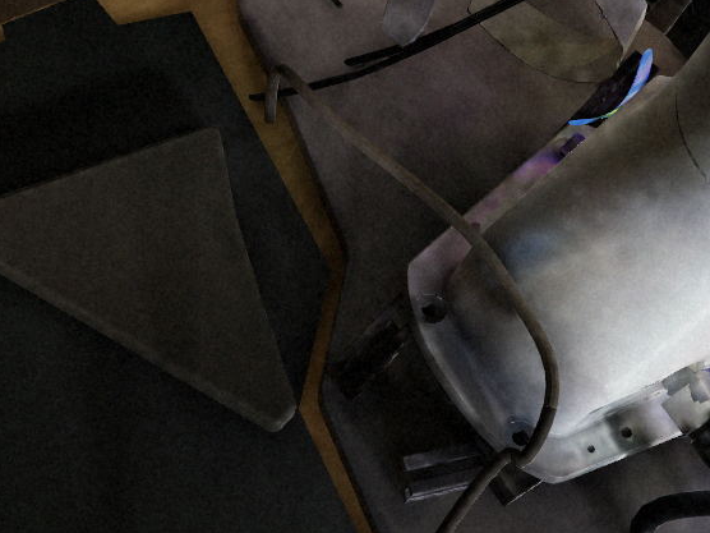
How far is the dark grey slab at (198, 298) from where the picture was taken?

0.592 meters.

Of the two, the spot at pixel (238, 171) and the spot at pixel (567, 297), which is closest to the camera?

The spot at pixel (567, 297).

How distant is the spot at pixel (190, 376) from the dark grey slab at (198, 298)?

0.043 meters.

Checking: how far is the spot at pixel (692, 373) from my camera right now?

0.536 meters.

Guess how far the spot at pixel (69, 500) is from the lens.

0.552 meters.

